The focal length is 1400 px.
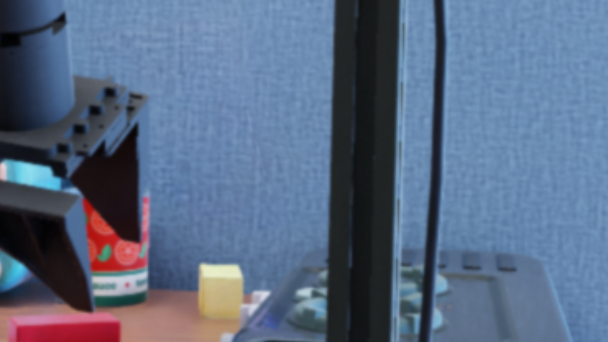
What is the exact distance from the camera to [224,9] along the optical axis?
42.27 inches

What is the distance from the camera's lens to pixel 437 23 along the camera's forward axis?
1.336 ft

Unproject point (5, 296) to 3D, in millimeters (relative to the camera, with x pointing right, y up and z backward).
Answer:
(-223, -94, -1044)

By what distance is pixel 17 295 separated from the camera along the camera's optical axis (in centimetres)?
105.2

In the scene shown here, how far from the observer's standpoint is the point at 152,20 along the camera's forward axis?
108.2cm

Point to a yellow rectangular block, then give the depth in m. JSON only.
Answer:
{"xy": [212, 281], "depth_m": 0.982}

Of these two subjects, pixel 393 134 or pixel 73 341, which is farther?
pixel 73 341

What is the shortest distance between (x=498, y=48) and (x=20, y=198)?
0.464m

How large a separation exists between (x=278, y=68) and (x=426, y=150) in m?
0.128

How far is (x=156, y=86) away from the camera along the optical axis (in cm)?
108.6

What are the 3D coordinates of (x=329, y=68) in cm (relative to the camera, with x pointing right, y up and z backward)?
(1.9, 7.8, -106.7)

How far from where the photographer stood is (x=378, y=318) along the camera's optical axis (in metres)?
0.422

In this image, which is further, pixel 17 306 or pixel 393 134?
pixel 17 306

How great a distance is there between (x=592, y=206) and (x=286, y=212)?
8.99 inches

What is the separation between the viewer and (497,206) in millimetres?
1059

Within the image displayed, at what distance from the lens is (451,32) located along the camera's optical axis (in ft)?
3.453

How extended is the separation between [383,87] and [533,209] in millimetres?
658
